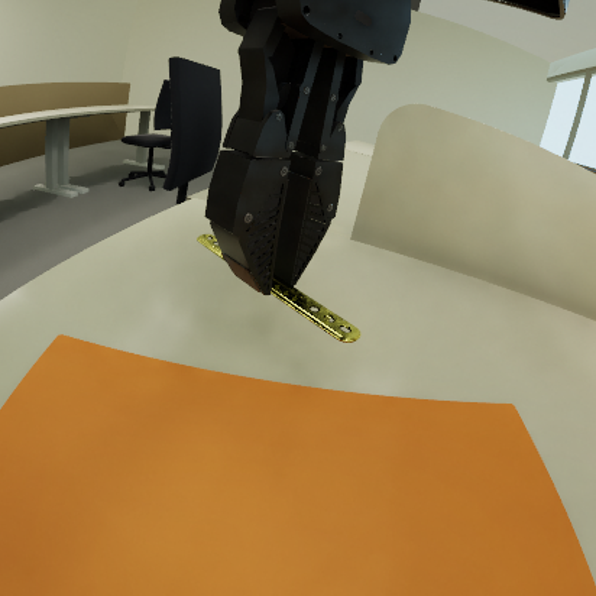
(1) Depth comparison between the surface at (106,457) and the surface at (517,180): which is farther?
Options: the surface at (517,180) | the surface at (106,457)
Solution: the surface at (517,180)
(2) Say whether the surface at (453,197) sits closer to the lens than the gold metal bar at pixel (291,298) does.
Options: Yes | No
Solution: No
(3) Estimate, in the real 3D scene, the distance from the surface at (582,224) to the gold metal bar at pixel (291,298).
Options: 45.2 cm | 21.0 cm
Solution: 45.2 cm
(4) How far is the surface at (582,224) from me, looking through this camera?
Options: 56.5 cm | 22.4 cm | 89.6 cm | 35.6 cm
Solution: 35.6 cm
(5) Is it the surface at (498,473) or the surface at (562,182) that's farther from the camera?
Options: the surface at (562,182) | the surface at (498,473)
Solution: the surface at (562,182)
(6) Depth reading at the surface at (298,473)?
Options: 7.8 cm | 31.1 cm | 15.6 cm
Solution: 15.6 cm
